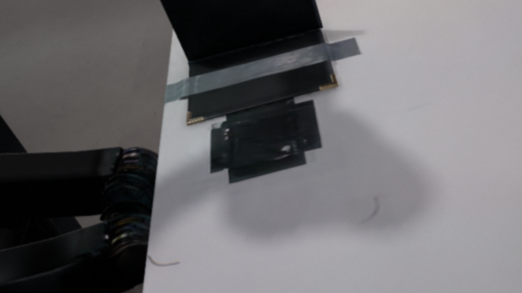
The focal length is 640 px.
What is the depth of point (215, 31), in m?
1.036
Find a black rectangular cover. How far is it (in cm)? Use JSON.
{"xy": [205, 107], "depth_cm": 96.3}
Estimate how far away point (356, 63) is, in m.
0.957
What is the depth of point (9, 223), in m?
1.347
